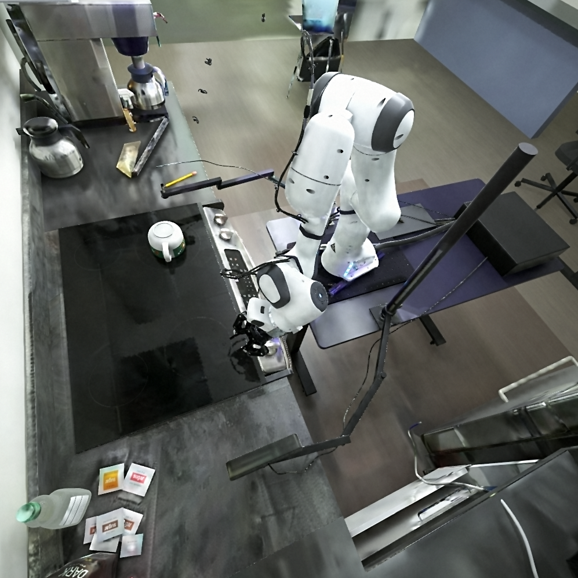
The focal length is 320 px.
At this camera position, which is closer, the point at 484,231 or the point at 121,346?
the point at 121,346

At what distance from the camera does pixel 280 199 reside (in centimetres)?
270.7

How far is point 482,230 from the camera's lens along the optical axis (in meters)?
1.380

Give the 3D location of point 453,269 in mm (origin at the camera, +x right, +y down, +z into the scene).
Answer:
(686, -83, 1348)

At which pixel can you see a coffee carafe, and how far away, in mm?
(55, 140), 1221 mm

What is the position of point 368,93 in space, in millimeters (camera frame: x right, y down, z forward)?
(146, -358, 591)

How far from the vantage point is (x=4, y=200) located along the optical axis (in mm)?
992

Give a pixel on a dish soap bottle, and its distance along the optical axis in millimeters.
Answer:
(61, 507), 658 millimeters

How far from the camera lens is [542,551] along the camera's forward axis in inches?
33.32

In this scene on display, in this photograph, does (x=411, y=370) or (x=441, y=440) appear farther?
(x=411, y=370)

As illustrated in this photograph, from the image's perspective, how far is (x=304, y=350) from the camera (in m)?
2.032

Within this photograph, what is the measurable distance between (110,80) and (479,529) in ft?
6.725

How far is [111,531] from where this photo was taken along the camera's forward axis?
73.9 centimetres

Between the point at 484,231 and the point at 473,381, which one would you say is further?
the point at 473,381

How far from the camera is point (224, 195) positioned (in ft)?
8.693

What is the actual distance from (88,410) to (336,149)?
35.95 inches

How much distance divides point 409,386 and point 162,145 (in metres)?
1.911

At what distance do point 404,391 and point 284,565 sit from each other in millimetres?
1409

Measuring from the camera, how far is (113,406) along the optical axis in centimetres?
88.9

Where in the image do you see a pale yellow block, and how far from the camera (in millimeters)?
(127,163), 1372 millimeters
